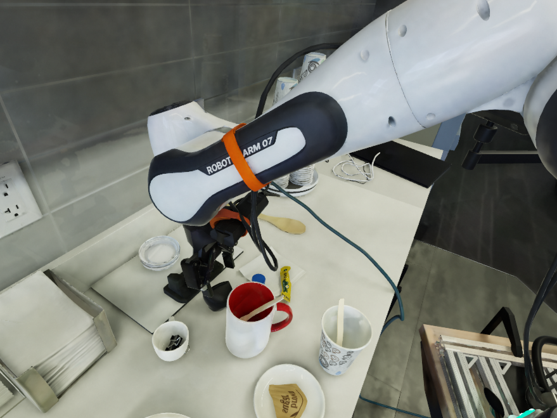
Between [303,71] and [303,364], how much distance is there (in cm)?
75.1

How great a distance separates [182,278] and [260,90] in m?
0.673

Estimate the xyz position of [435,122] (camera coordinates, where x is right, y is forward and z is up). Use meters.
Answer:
(0.141, 0.284, 0.077)

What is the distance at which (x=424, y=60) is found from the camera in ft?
0.790

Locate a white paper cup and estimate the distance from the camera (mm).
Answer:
[332, 365], 545 mm

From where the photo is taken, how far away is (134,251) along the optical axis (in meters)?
0.759

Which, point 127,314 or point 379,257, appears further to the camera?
point 379,257

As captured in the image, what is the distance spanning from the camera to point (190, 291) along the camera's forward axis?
0.672 m

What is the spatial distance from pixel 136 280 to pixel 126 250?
8.4 centimetres

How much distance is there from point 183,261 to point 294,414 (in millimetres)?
315

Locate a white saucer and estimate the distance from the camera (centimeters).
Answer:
[315,407], 51.1 centimeters

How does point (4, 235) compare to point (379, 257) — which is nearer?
point (4, 235)

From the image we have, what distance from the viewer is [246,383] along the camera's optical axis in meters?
0.543

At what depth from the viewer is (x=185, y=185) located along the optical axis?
1.127 feet

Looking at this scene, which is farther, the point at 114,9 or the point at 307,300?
the point at 307,300

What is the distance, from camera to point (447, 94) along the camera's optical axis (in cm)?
25.0

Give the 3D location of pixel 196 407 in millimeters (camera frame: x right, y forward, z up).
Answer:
(-138, 504, -331)

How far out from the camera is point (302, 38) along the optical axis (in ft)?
3.815

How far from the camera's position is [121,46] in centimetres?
57.5
